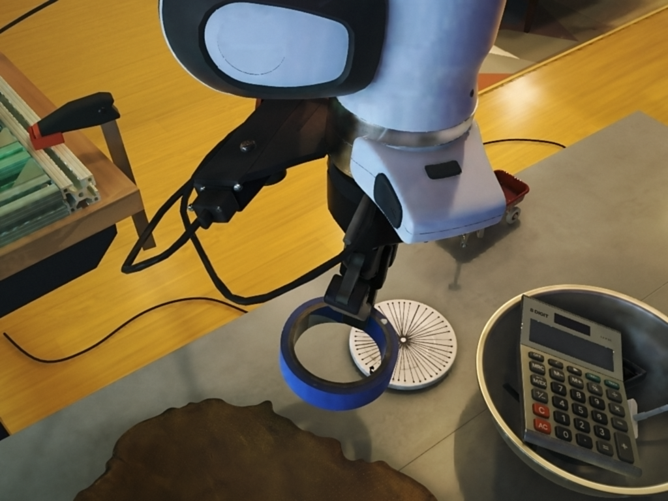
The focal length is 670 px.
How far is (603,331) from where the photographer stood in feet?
1.95

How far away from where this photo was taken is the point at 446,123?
1.226 ft

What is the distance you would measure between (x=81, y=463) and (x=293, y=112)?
1.153 feet

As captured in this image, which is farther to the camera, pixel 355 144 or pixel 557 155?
pixel 557 155

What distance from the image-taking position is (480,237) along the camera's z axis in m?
0.75

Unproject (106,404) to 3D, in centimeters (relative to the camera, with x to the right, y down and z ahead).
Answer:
(-20.7, 13.9, 60.6)

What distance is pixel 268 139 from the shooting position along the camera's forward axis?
0.42 m

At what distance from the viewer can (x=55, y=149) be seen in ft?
2.51

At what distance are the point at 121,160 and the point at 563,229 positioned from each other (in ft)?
1.77

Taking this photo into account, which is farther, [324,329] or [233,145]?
[324,329]

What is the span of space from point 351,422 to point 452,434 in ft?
0.29

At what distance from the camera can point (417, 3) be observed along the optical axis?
31.8cm

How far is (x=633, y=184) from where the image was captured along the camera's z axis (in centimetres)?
82.2

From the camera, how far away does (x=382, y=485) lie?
51.1 cm

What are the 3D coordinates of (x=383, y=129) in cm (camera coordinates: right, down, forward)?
(2.8, -6.8, 37.3)

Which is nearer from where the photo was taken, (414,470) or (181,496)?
(181,496)

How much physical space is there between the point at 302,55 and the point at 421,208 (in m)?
0.10
